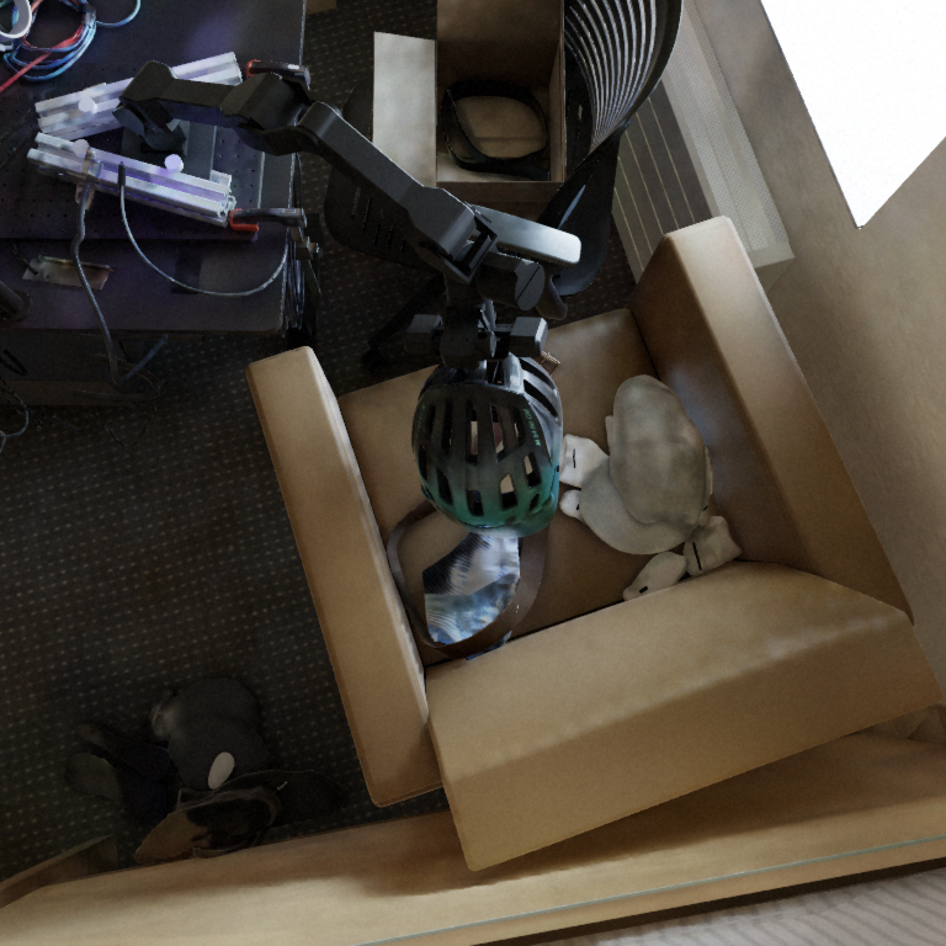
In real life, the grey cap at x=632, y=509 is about 0.26 m long.
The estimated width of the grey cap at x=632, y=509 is 0.16 m.
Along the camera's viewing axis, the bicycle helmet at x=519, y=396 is 1.12 m out.
